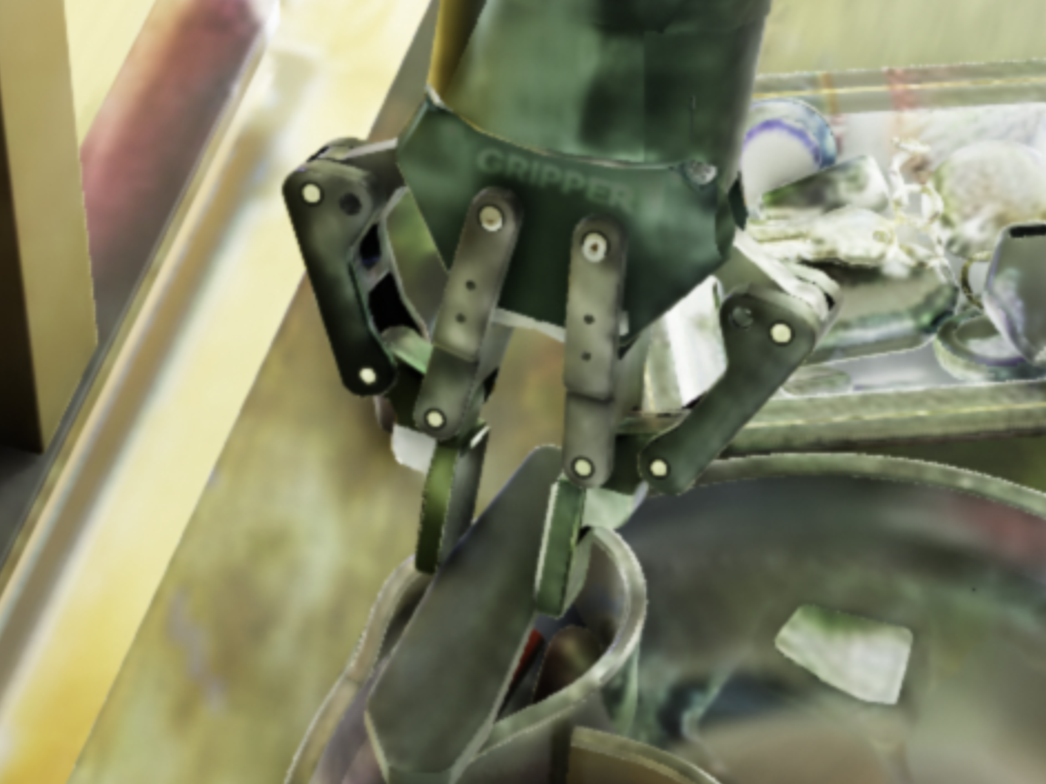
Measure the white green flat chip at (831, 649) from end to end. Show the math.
True size ≈ 3.6 cm
Opposite edges: (775, 635), (905, 669)
Apparent size = √((905 − 775)² + (669 − 635)²) = 134 px
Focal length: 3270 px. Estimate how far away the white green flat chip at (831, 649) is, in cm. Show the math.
Depth = focal length × true size / apparent size = 3270 × 3.6 / 134 = 87.9 cm
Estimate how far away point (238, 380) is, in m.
1.916
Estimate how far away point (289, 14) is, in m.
2.096
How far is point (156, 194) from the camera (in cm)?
190.5
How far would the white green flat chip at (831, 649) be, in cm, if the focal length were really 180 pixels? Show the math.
Depth = focal length × true size / apparent size = 180 × 3.6 / 134 = 4.8 cm
